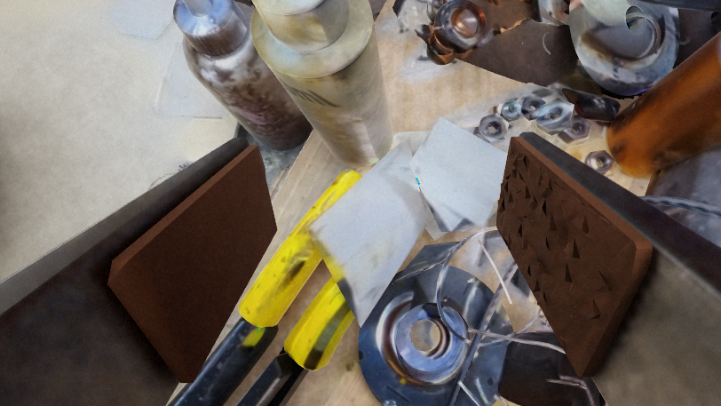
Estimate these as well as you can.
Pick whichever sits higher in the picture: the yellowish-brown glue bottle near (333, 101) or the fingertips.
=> The yellowish-brown glue bottle near (333, 101) is higher in the picture.
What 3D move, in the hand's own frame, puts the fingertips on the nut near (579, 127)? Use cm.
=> It's 12.6 centimetres to the right, 2.0 centimetres down and 13.8 centimetres forward.
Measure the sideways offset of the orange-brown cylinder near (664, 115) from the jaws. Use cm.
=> It comes to 14.2 centimetres to the right.
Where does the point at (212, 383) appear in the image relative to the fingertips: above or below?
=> The point at (212, 383) appears below the fingertips in the image.
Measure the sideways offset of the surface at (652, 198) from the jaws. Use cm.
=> It comes to 11.5 centimetres to the right.
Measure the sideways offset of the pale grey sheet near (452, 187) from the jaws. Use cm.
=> It comes to 3.9 centimetres to the right.
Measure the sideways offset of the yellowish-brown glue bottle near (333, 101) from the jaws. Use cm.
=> It comes to 2.1 centimetres to the left.
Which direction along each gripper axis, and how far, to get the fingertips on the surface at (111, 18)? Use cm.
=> Using the gripper's own axes, the move from the fingertips to the surface at (111, 18) is 22.0 centimetres to the left, 4.3 centimetres up and 23.3 centimetres forward.
